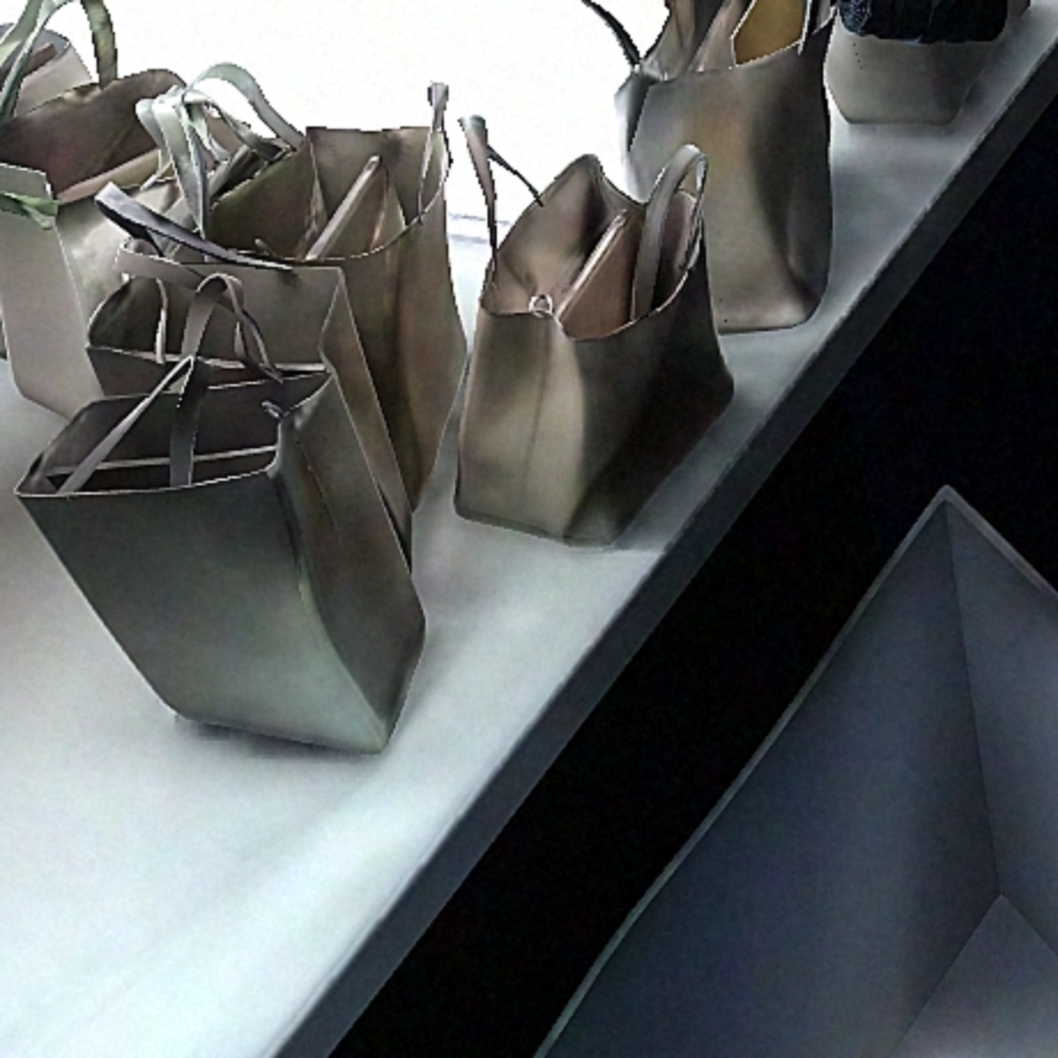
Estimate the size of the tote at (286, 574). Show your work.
Real size ≈ 35.2 cm
Edges: (106, 398), (406, 691)
Size in pixels = √((406 − 106)² + (691 − 398)²) = 419 px
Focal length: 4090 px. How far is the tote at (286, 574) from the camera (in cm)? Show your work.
Distance = focal length × real size / size in pixels = 4090 × 35.2 / 419 = 343.6 cm
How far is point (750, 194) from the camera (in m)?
3.72
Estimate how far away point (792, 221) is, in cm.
374.9
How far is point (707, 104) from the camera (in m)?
3.70
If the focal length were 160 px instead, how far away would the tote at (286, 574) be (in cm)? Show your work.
Distance = focal length × real size / size in pixels = 160 × 35.2 / 419 = 13.4 cm
